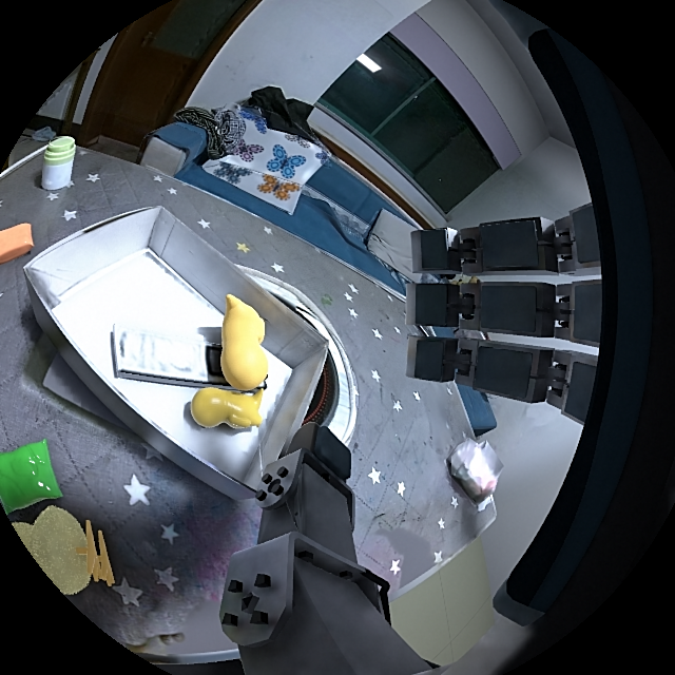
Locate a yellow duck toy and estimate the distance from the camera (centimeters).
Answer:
(238,346), 22.2 centimeters

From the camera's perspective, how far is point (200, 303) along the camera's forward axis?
0.29 m

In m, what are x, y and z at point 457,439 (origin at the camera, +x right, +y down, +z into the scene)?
(0.279, 0.237, 0.527)

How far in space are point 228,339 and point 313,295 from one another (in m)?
0.25

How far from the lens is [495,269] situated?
111 millimetres

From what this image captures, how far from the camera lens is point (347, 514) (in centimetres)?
8.2

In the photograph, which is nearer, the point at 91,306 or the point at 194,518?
the point at 194,518

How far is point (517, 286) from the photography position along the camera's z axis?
0.335 ft

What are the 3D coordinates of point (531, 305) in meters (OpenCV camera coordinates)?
(0.091, -0.015, 0.097)

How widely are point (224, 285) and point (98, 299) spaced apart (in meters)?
0.15

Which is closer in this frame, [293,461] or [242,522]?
[293,461]

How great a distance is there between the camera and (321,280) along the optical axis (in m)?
0.52

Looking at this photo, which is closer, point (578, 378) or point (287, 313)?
point (578, 378)

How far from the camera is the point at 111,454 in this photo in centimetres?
14.1

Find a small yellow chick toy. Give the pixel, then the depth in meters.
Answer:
(204, 406), 0.197 meters

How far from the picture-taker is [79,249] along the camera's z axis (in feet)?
0.49

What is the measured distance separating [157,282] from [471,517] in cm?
68.3

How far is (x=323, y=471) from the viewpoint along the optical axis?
0.304ft

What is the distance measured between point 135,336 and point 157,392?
5.8 centimetres

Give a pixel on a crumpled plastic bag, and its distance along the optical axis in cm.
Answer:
[479,478], 38.6 cm
